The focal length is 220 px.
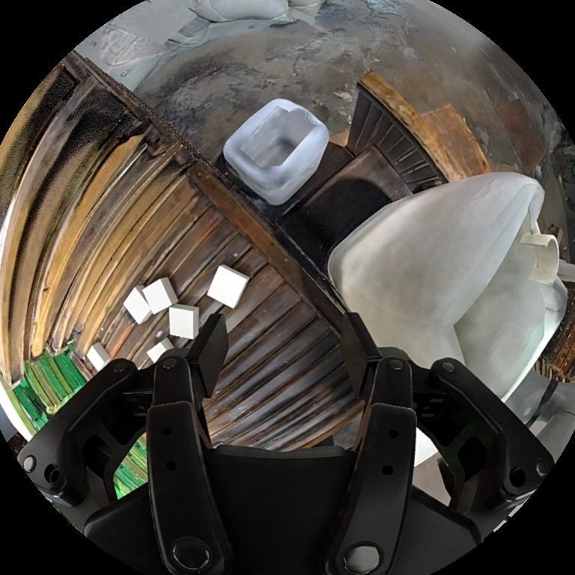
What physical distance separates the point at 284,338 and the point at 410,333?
0.797ft

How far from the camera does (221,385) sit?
0.374m

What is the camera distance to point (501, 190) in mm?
118

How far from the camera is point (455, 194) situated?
0.557 feet

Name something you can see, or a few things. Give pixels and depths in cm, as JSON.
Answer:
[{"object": "white block", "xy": [230, 293], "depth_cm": 32.1}, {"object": "white container", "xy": [287, 145], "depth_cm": 80.8}]

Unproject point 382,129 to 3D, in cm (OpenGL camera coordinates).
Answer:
(22.6, 37.5, -39.5)

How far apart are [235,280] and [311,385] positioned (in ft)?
0.762

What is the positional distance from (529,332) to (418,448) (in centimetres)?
144.6

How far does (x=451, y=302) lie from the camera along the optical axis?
12.3 cm

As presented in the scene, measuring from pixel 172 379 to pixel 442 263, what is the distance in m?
0.173

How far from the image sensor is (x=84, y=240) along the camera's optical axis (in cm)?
23.7

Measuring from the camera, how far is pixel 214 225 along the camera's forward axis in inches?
13.01

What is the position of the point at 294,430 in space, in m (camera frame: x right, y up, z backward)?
(0.015, -0.300, -0.396)

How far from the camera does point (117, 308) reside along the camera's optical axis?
35.0 centimetres

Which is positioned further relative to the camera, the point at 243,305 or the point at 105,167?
the point at 243,305

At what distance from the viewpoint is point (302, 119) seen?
56.1 centimetres

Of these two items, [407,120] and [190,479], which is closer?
[190,479]
